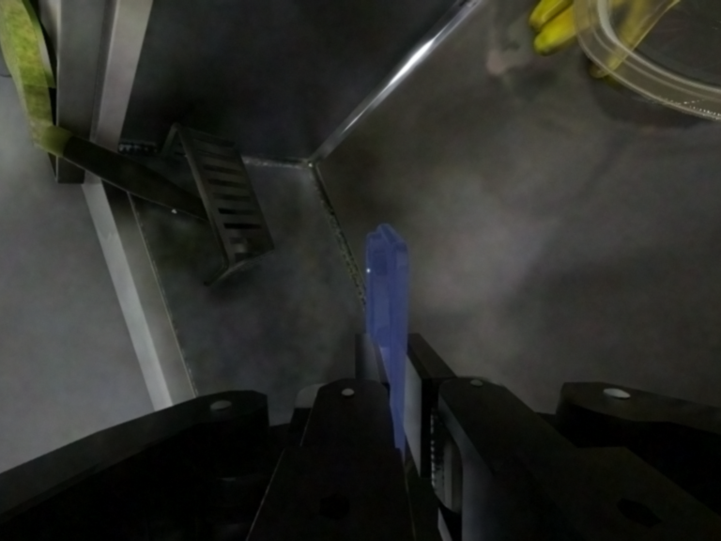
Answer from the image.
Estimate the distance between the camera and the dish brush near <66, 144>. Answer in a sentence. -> The dish brush near <66, 144> sits about 9.2 inches away.
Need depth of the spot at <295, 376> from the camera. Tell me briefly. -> Roughly 12.4 inches.
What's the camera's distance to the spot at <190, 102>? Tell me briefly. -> Somewhere near 10.6 inches.
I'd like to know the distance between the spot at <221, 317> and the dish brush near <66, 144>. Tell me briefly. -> About 6.9 inches apart.
